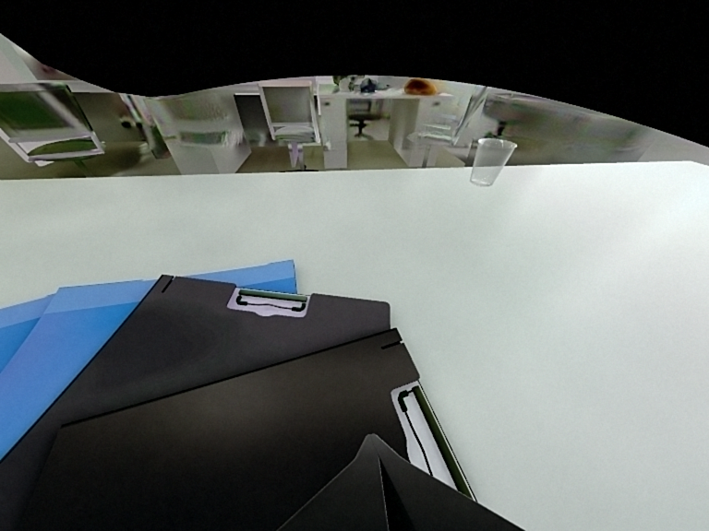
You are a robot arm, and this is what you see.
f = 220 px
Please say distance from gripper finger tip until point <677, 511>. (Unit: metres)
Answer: 0.294
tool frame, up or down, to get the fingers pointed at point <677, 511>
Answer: down
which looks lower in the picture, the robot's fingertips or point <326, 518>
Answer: point <326, 518>
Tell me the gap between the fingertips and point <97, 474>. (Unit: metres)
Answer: 0.236
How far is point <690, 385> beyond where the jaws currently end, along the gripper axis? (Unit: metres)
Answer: 0.159
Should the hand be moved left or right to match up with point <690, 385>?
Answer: right
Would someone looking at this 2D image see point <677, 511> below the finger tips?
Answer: yes
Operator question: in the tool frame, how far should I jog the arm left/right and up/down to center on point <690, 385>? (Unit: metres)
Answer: 0.374 to the right, 0.040 down
